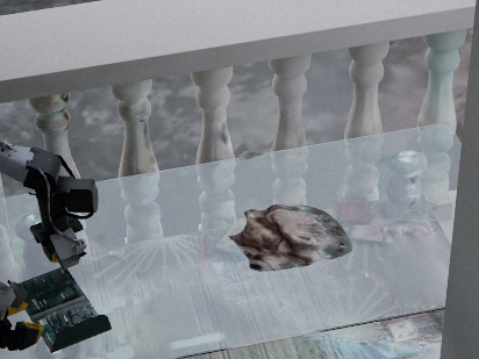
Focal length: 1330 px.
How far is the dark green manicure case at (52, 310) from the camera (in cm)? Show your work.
True size ≈ 13.3 cm
Endpoints: (31, 319), (86, 297)
Size in the image = √((86 − 31)² + (319 − 297)²) = 59 px
Depth = focal length × true size / size in the image = 1330 × 13.3 / 59 = 299.8 cm
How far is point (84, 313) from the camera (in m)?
2.912
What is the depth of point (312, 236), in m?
3.003
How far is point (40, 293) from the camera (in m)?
2.959
